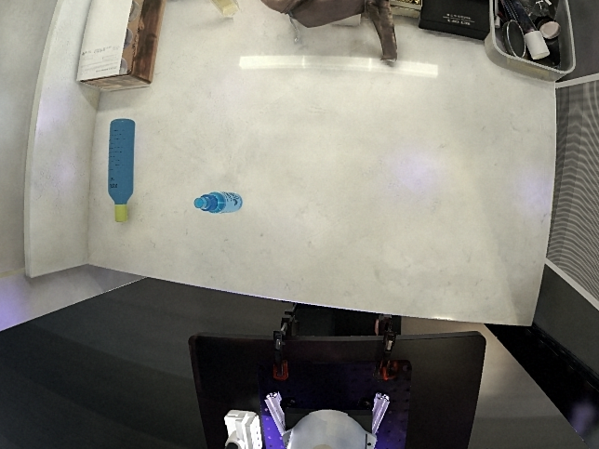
In camera coordinates, the clear perfume bottle seen at (227, 7) has a depth of 501 mm.
The translucent plastic bin seen at (497, 57) is at a depth of 431 mm.
Relative to the camera, the surface at (404, 312) sits at a depth of 508 mm.
Between the surface at (461, 186) and the surface at (160, 135), the object deeper in the scene is the surface at (160, 135).
Depth-wise, of the surface at (499, 77) and the surface at (584, 422), the nearer is the surface at (584, 422).
Relative to the camera, the surface at (32, 283) sits at a depth of 482 mm.
Along the camera's viewing axis, the surface at (419, 182) is 492 mm out.
Measured in 3D, the distance from the clear perfume bottle seen at (227, 7) to the translucent plastic bin seen at (497, 57) is 438 mm.
